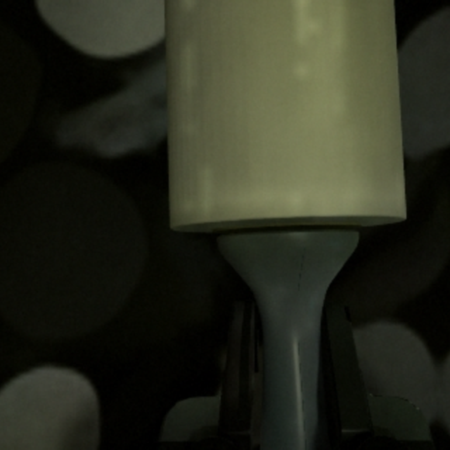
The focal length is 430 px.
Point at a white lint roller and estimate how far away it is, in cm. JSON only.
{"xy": [319, 94], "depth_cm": 8.9}
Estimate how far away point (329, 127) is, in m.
0.089
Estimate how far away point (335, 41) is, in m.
0.091
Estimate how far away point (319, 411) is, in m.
0.106
